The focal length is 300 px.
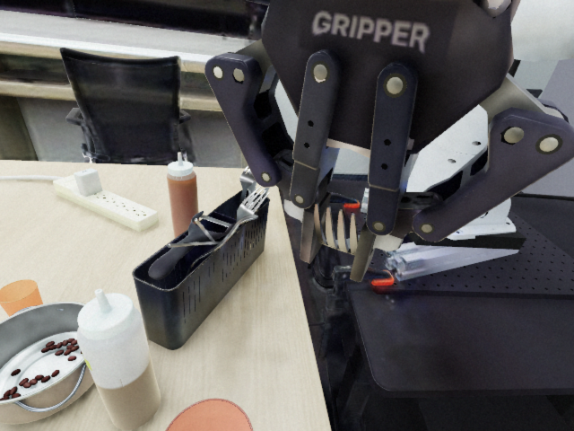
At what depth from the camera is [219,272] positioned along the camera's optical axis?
0.438m

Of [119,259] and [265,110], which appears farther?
[119,259]

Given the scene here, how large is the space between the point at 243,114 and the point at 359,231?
0.526m

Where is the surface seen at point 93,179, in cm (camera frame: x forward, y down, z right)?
(66.1, -7.6, -40.3)

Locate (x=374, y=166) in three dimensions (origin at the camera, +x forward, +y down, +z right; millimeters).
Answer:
(109, -18, 32)

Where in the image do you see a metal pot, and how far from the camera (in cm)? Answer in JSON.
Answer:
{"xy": [40, 329], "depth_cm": 39.4}

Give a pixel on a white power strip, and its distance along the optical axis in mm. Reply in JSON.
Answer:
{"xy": [69, 191], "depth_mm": 672}

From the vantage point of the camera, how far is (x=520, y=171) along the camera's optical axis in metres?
0.090

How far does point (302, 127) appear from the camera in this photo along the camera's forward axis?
11.4cm

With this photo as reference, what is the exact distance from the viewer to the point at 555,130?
0.080 meters

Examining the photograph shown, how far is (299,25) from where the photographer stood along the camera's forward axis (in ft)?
0.332

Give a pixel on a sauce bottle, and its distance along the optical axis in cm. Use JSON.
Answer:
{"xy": [120, 373], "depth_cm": 27.4}

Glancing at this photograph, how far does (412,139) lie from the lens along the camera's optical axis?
10.5 cm

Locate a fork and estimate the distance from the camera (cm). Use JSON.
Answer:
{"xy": [341, 246], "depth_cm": 15.9}

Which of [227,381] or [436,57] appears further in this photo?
[227,381]

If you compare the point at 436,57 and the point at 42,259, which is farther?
the point at 42,259

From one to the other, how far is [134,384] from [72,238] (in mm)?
402

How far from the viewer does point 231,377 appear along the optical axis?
377 mm

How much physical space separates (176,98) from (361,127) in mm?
1647

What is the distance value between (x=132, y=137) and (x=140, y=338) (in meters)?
1.487

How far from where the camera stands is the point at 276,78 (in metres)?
0.137
